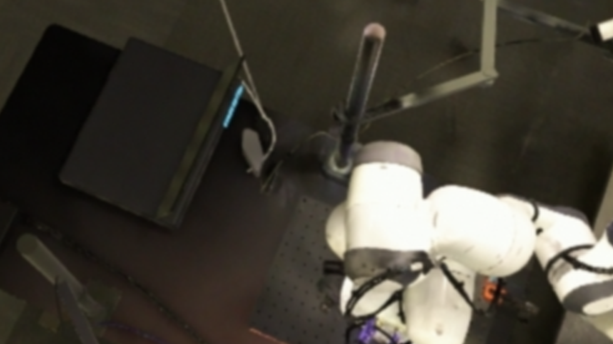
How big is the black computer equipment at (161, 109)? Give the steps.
True size: about 36.4 cm
Edges: (116, 205), (186, 57)
Size in the image = sqrt((186 - 116)^2 + (205 - 57)^2) = 164 px
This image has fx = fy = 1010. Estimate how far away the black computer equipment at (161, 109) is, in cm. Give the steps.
Distance from the camera = focal length * true size / size in the image = 1010 * 36.4 / 164 = 224.2 cm
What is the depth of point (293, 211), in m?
2.174
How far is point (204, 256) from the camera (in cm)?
214.3
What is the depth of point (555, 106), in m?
3.261
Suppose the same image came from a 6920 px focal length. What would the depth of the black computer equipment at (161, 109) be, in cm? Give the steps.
Distance from the camera = focal length * true size / size in the image = 6920 * 36.4 / 164 = 1535.9 cm
